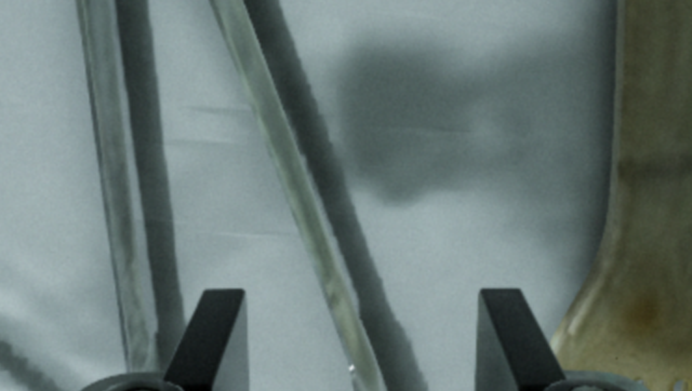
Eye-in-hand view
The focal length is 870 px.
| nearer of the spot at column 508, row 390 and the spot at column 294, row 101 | spot at column 508, row 390 |
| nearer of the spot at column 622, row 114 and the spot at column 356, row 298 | spot at column 622, row 114 |
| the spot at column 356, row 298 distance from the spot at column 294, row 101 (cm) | 6.2 |
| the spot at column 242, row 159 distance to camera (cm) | 21.8 |
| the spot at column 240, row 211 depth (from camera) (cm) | 22.6 |
